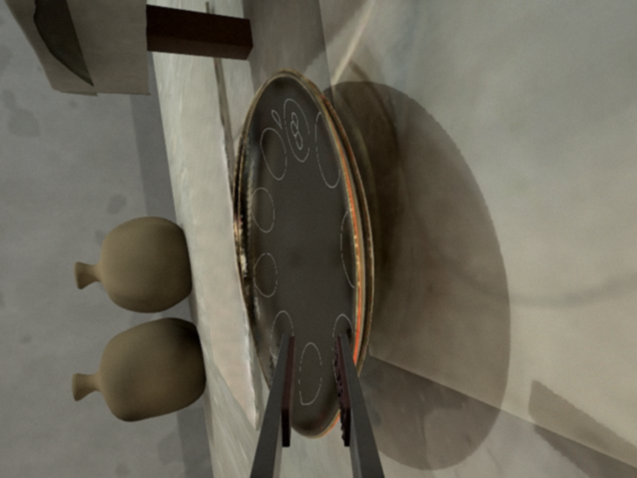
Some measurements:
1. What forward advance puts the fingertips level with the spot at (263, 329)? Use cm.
23.6
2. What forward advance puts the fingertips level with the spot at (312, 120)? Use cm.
13.6
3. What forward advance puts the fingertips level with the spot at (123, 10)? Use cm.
24.6
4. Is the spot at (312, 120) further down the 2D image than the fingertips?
no
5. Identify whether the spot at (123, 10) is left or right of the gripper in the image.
left
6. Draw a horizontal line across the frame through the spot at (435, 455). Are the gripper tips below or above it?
above
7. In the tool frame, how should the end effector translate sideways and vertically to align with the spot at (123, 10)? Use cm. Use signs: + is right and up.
(-19.2, 23.6)
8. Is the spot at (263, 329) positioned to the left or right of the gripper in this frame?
left
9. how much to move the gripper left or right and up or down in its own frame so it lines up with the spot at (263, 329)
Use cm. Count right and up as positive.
(-6.4, -12.1)
